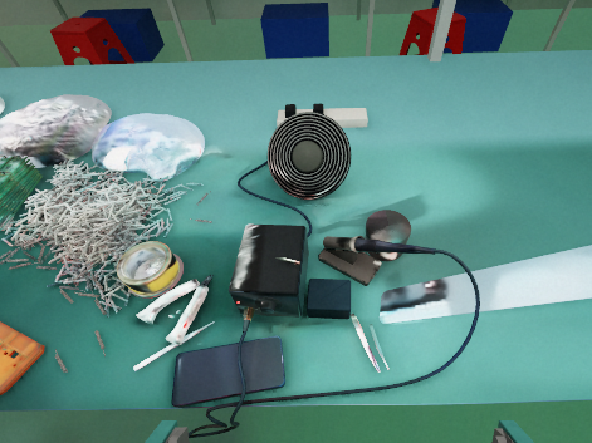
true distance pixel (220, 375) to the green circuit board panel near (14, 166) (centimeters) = 73
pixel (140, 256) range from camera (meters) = 0.65
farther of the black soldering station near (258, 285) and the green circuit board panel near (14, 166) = green circuit board panel
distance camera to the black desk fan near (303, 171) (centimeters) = 68
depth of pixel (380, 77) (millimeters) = 1111
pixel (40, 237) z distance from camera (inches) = 29
